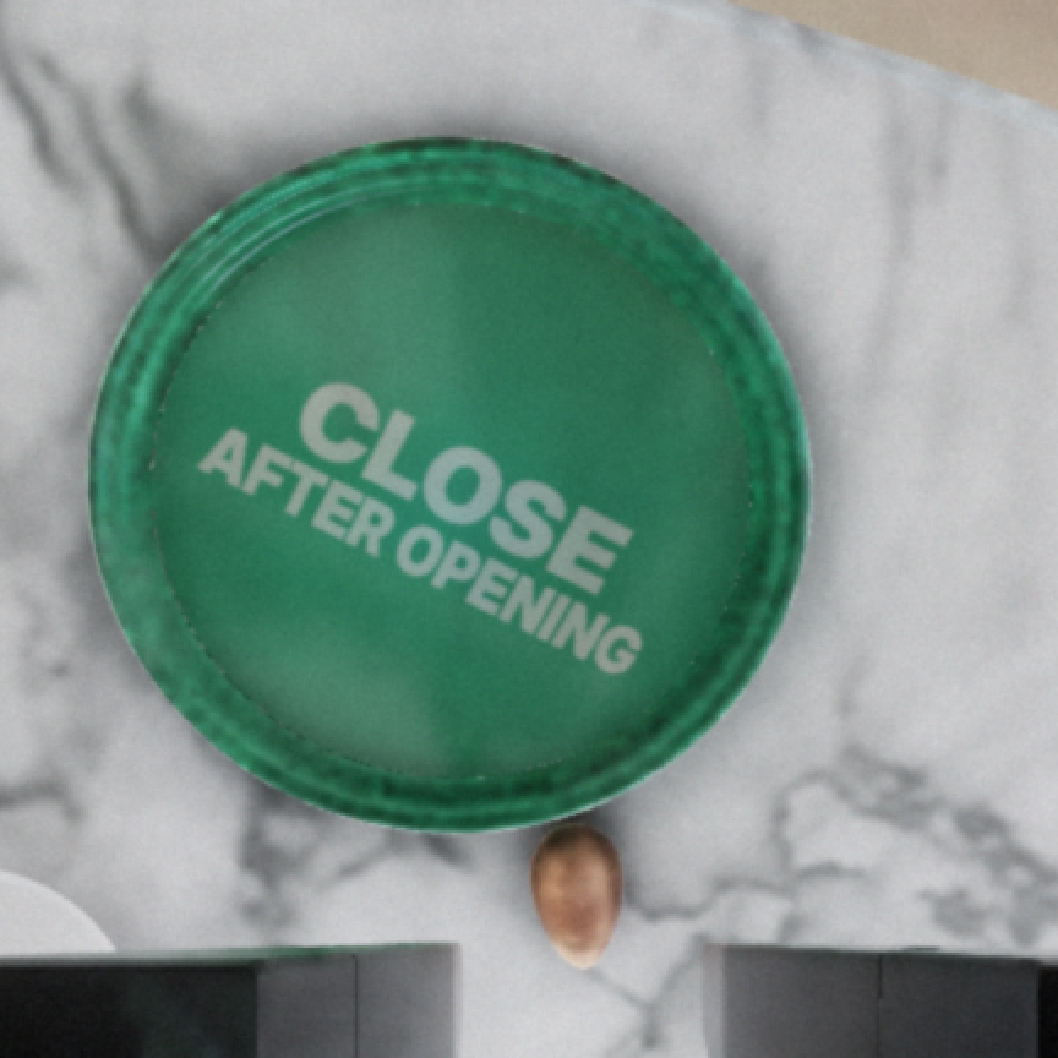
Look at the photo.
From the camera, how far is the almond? 15.0 centimeters.
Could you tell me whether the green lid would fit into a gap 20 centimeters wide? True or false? True.
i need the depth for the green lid 13.7 centimeters.
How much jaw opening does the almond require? 1.3 centimeters.
